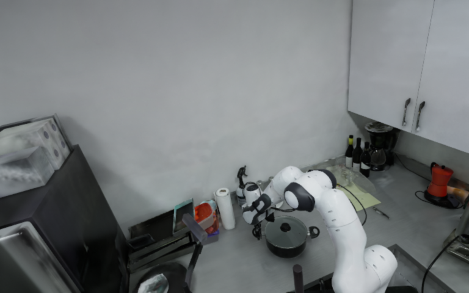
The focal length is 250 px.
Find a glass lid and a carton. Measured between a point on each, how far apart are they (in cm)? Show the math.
Glass lid: at (295, 229), depth ~ 140.0 cm
Carton: at (35, 167), depth ~ 96.1 cm
Gap in the image plane ~ 119.1 cm
Depth gap = 140.0 - 96.1 = 43.9 cm
Distance = sqrt(gap in the image plane**2 + depth gap**2) = sqrt(119.1**2 + 43.9**2) = 126.9 cm
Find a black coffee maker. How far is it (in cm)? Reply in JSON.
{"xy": [387, 144], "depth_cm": 188.4}
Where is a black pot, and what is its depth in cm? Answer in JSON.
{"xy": [294, 251], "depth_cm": 133.1}
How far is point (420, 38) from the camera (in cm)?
123.8
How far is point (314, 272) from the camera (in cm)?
128.9
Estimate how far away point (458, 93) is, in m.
1.148
